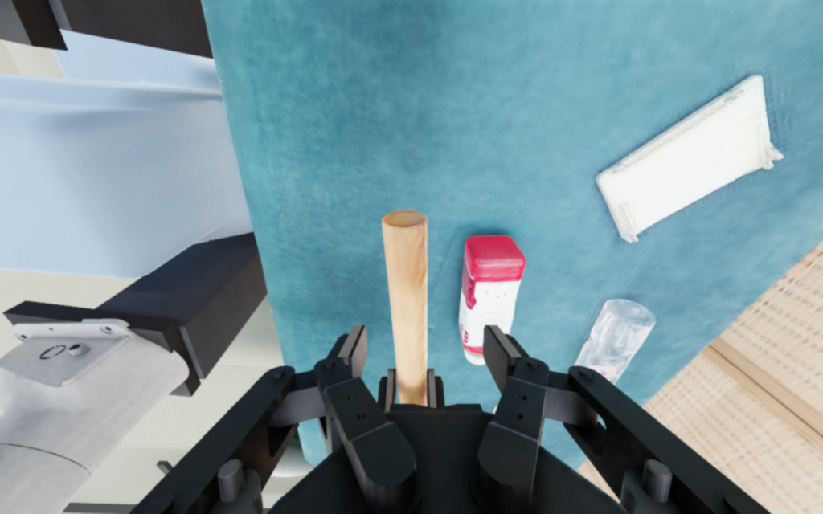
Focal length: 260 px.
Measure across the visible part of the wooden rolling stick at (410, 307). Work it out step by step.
True size ≈ 2.5 cm
Edge pixels: (390, 307), (427, 307)
Size in pixels = 427 − 390 = 37 px
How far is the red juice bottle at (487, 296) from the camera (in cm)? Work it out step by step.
True size ≈ 6.6 cm
Edge pixels: (461, 294), (515, 299)
Size in pixels = √((515 − 461)² + (299 − 294)²) = 54 px
Depth = focal length × true size / size in pixels = 260 × 6.6 / 54 = 31.8 cm
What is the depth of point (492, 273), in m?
0.276
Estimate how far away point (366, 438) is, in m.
0.065
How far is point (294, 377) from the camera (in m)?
0.103
